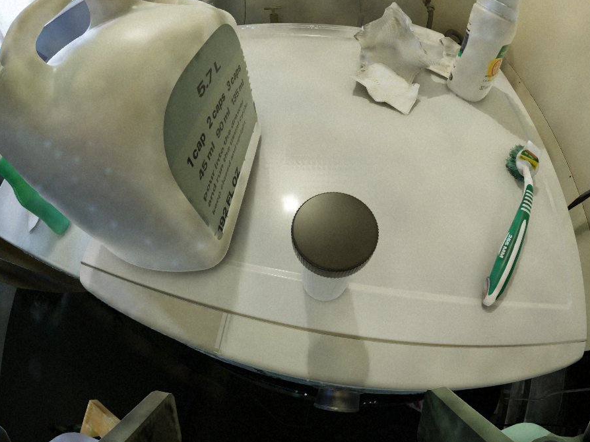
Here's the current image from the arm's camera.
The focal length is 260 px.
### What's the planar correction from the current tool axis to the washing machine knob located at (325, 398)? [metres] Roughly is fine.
0.03 right, then 0.10 down

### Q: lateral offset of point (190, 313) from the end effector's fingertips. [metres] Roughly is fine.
0.10 left

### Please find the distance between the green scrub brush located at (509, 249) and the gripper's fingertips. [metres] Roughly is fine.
0.26

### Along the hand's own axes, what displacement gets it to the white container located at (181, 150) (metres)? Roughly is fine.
0.07 left, then 0.12 up, then 0.07 forward

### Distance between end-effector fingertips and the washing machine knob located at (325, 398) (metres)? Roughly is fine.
0.21

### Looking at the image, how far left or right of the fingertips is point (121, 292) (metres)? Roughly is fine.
0.19 left

